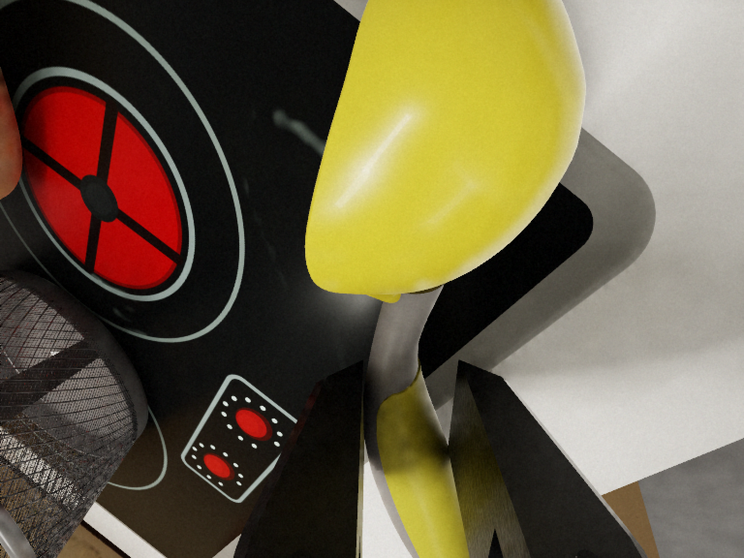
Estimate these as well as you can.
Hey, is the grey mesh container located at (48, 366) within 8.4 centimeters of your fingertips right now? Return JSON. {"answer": false}
